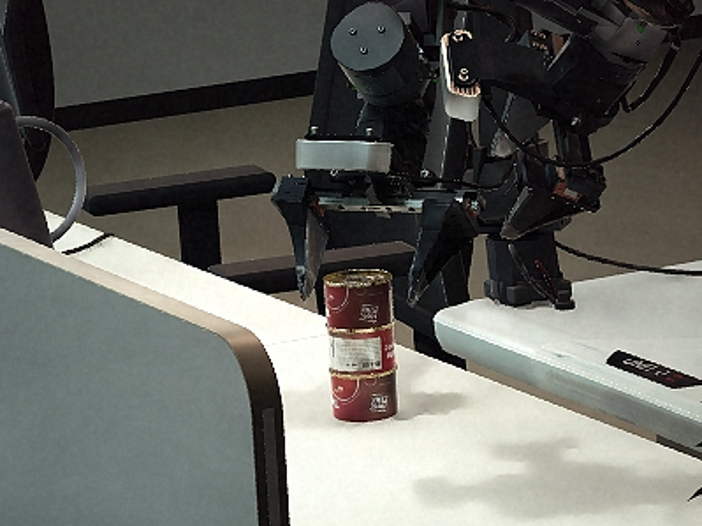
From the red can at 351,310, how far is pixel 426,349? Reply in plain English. Straight-line distance, the red can at 351,310 to pixel 426,349: 1.65m.
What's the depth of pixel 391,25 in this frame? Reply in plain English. From the look of it, pixel 391,25 is 2.78m from the camera.
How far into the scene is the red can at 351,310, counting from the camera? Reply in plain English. The red can at 351,310 sits 2.76m from the camera.
